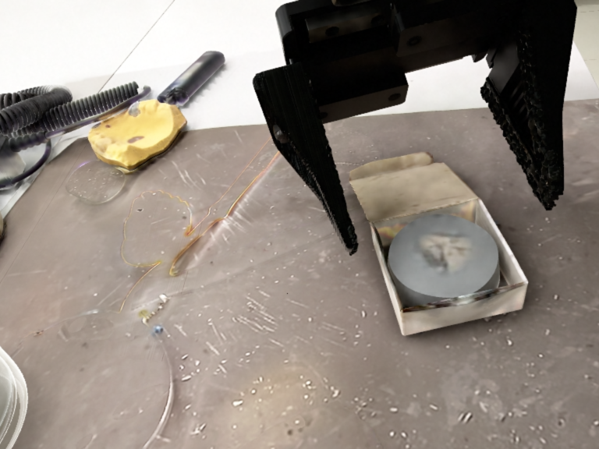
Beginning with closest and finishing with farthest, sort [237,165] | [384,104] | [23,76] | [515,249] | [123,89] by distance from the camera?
[515,249], [384,104], [237,165], [123,89], [23,76]

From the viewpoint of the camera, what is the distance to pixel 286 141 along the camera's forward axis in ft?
0.789

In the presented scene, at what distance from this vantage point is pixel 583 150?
10.72 inches

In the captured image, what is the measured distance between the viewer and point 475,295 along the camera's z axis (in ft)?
0.643

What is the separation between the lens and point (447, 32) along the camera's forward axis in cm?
20.8

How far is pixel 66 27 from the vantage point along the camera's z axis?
56.1cm

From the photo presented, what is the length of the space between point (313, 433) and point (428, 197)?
0.121m

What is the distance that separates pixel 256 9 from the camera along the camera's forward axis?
50.8 cm

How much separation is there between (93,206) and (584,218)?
272 mm

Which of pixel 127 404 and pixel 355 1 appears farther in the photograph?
pixel 127 404

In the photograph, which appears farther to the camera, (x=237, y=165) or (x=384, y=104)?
(x=237, y=165)

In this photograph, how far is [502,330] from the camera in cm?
20.3

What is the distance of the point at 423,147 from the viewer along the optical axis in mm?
299

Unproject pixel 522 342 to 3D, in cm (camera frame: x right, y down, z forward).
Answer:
(8.8, 4.7, 19.8)

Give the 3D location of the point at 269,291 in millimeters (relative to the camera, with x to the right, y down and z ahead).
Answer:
(-14, 32, 241)

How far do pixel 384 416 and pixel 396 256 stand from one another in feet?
0.220

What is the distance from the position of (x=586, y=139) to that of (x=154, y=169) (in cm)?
25.9
